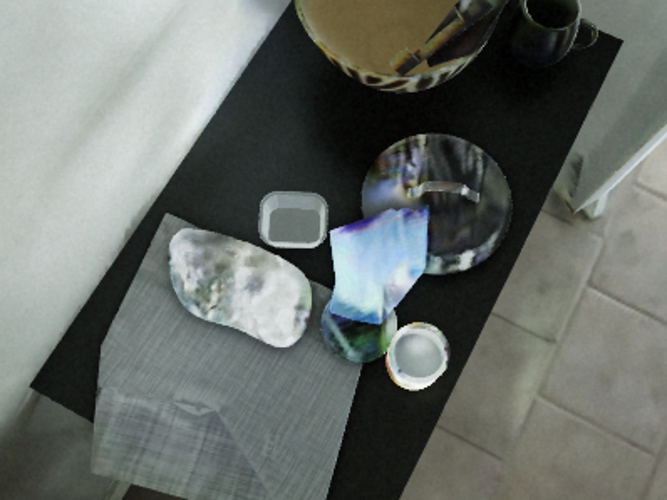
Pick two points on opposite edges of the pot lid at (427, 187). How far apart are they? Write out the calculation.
Physical span ≈ 21.5 cm
Edges: (387, 149), (494, 250)
Span in pixels = √((494 - 387)² + (250 - 149)²) = 147 px
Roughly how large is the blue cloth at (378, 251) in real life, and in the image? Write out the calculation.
Physical span ≈ 16.0 cm
Edges: (378, 213), (378, 323)
Span in pixels = 323 - 213 = 110 px
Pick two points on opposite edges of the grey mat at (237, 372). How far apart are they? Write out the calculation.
Physical span ≈ 34.8 cm
Edges: (105, 336), (351, 404)
Span in pixels = √((351 - 105)² + (404 - 336)²) = 255 px
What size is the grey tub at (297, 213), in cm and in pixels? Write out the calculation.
Physical span ≈ 9.4 cm
Edges: (259, 219), (326, 219)
Span in pixels = 326 - 259 = 67 px
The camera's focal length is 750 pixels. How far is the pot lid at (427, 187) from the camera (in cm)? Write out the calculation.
Depth = focal length × physical span / span in pixels = 750 × 21.5 / 147 = 109.7 cm
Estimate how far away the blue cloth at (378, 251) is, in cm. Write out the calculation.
Depth = focal length × physical span / span in pixels = 750 × 16.0 / 110 = 109.1 cm
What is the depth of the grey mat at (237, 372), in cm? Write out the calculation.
Depth = focal length × physical span / span in pixels = 750 × 34.8 / 255 = 102.4 cm
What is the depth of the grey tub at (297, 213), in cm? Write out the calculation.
Depth = focal length × physical span / span in pixels = 750 × 9.4 / 67 = 105.2 cm
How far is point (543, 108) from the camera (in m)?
1.16
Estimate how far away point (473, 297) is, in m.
1.07
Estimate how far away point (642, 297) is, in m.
1.85
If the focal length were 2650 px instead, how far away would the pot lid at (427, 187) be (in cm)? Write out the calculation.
Depth = focal length × physical span / span in pixels = 2650 × 21.5 / 147 = 387.6 cm
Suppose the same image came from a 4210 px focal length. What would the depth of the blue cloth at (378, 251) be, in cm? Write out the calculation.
Depth = focal length × physical span / span in pixels = 4210 × 16.0 / 110 = 612.4 cm
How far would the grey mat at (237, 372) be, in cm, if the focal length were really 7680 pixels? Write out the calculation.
Depth = focal length × physical span / span in pixels = 7680 × 34.8 / 255 = 1048.1 cm
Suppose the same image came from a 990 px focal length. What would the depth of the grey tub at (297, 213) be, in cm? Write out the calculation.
Depth = focal length × physical span / span in pixels = 990 × 9.4 / 67 = 138.9 cm
